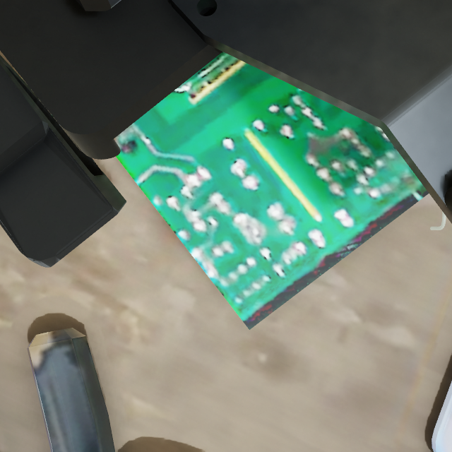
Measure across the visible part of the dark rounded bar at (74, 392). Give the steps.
Physical size ≈ 2.0 cm
Edge pixels: (39, 401), (100, 387)
Size in the image = sqrt((100 - 39)^2 + (401 - 387)^2) = 63 px
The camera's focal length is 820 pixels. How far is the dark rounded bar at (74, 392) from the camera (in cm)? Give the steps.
Depth = focal length * physical size / size in the image = 820 * 2.0 / 63 = 26.0 cm
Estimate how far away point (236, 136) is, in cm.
23.1
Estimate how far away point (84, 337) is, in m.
0.259
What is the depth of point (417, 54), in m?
0.126
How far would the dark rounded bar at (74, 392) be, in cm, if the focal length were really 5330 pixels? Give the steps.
Depth = focal length * physical size / size in the image = 5330 * 2.0 / 63 = 169.2 cm
